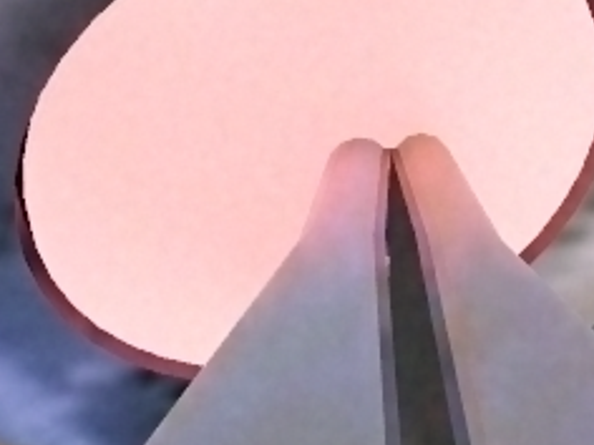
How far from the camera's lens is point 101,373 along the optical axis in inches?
4.95

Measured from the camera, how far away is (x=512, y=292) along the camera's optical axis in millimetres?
93

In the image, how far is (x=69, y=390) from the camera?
126 millimetres

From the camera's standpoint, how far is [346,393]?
8.2cm

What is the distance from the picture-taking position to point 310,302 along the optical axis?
0.092 meters

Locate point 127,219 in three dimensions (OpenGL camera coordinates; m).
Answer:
(-0.010, 0.000, -0.116)

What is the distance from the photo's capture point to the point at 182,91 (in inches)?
4.35

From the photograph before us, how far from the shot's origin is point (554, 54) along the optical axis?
0.386ft

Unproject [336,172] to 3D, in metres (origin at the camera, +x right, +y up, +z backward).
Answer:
(0.002, 0.003, -0.111)

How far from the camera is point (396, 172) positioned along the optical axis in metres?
0.113

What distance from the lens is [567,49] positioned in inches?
4.64
